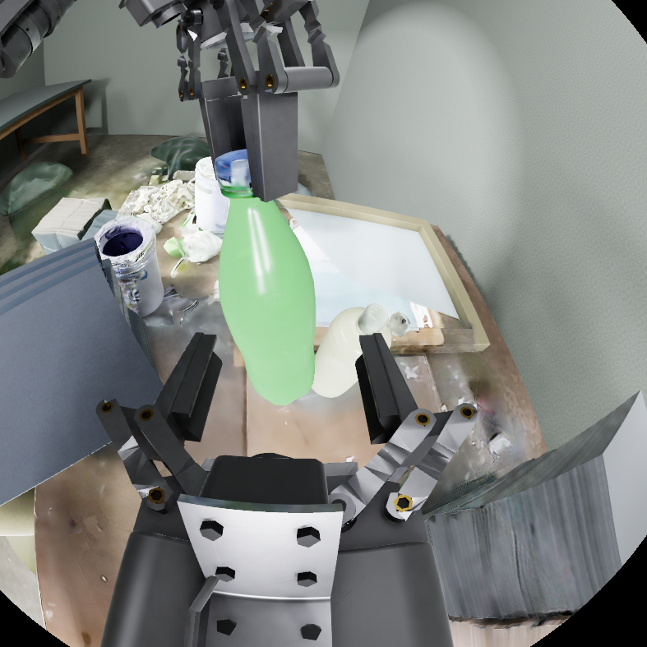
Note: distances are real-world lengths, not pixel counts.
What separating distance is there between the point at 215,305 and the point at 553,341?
32.17 inches

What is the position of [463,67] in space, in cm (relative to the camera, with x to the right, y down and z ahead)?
(63.3, -104.9, 79.7)

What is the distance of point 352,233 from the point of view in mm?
764

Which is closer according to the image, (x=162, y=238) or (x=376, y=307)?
(x=376, y=307)

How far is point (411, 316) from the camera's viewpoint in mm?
651

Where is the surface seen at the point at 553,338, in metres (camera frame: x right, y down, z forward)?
(0.605, 0.058, 0.608)

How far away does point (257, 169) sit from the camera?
0.126 m

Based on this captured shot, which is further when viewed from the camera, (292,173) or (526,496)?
(526,496)

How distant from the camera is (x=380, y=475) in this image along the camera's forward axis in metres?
0.084

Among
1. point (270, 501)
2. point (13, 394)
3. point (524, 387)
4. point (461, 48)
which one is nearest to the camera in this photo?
point (270, 501)

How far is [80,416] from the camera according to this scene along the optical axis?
14.5 cm

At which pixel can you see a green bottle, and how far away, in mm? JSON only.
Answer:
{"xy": [267, 278], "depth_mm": 174}

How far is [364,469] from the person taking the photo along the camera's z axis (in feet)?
0.282

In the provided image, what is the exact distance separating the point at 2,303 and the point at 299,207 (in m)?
0.712

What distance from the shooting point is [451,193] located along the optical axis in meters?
1.012

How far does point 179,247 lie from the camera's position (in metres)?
0.538

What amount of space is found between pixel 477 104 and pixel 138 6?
47.89 inches

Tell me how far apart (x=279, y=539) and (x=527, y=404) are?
2.610 feet

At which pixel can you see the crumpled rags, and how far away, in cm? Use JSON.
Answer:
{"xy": [164, 210], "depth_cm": 59.5}
